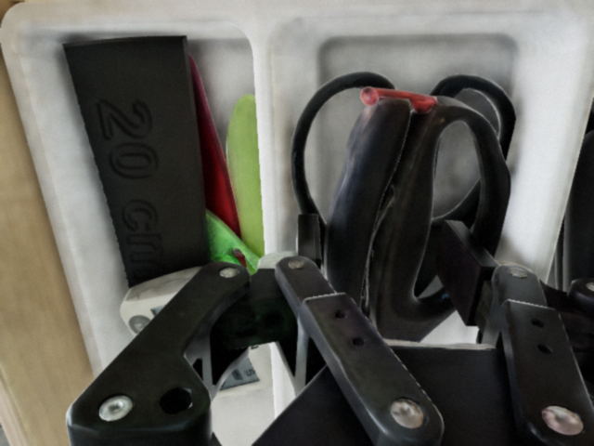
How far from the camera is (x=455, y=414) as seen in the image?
0.078 m

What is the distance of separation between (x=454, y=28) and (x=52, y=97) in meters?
0.152

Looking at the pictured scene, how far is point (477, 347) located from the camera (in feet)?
0.315

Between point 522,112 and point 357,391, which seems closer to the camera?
point 357,391

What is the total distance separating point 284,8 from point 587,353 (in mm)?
129

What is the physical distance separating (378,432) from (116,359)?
5.1cm

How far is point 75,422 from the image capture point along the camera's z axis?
70 mm

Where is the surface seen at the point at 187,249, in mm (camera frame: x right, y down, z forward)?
(-53, 13, 209)

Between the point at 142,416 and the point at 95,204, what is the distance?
14.8cm

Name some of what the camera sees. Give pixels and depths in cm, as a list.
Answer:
- black knife guard (148, 210): 20.0 cm
- black kitchen scissors (350, 226): 15.5 cm

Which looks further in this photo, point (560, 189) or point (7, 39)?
point (7, 39)

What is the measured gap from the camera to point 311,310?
94mm

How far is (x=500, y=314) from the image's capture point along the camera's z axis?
4.07 inches

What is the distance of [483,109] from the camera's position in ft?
0.553

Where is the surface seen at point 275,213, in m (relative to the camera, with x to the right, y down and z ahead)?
(-0.008, -0.004, 0.157)

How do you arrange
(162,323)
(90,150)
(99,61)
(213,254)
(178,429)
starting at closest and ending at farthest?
(178,429) → (162,323) → (99,61) → (90,150) → (213,254)

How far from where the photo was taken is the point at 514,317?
0.095 metres

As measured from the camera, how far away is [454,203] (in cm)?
18.6
